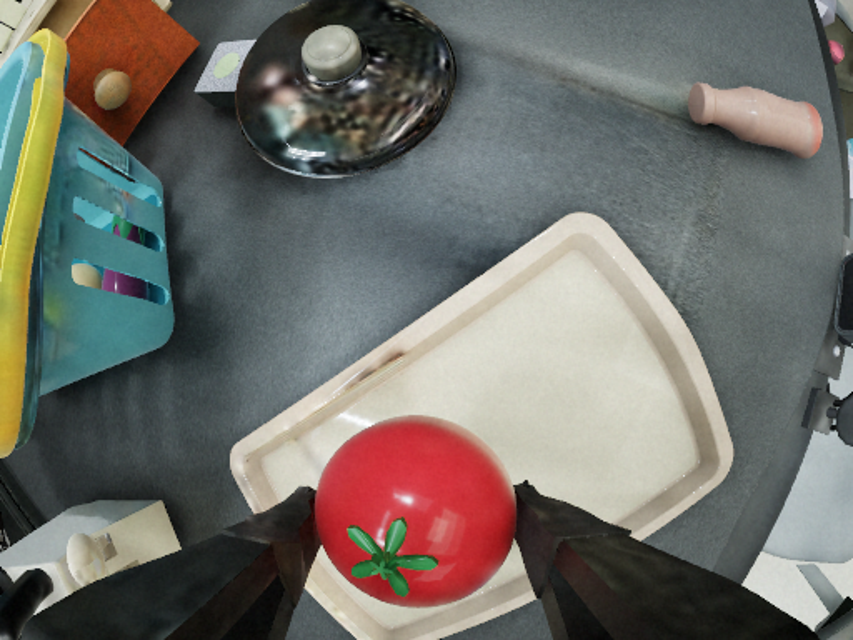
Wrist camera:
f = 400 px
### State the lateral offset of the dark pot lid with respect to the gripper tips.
Left 49 millimetres

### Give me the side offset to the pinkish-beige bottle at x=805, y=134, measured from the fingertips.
Right 192 millimetres

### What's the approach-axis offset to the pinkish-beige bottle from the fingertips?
62 millimetres

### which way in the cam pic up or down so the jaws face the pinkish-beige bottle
Up

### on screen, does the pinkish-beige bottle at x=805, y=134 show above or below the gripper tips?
Above

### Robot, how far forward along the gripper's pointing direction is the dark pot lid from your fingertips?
104 millimetres

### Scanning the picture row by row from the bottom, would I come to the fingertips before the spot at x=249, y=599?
No

